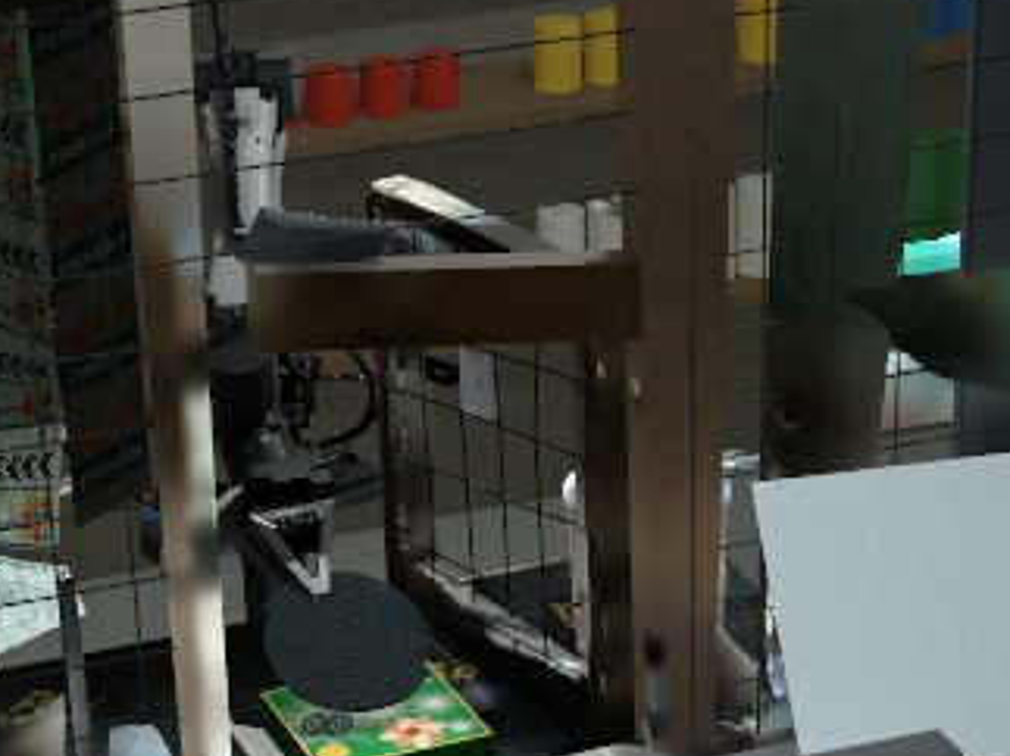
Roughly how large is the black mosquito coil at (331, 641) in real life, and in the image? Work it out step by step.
True span ≈ 12.3 cm
Edges: (263, 641), (427, 641)
Span in the image = 427 - 263 = 164 px
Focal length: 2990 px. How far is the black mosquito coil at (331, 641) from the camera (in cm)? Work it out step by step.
Depth = focal length × true span / span in the image = 2990 × 12.3 / 164 = 224.2 cm
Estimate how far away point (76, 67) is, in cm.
188.6
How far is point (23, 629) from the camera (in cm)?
203.7
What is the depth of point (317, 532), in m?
2.291
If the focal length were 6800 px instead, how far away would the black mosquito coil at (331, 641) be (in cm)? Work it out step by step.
Depth = focal length × true span / span in the image = 6800 × 12.3 / 164 = 510.0 cm
